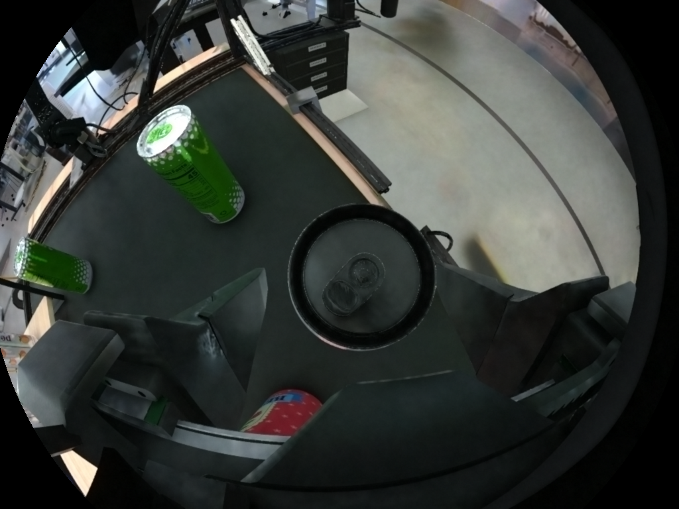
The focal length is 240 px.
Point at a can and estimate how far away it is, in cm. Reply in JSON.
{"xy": [388, 291], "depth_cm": 8.6}
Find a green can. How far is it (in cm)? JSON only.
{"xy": [193, 179], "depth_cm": 16.7}
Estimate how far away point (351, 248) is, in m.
0.090
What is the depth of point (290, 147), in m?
0.282
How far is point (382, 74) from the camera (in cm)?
148.7
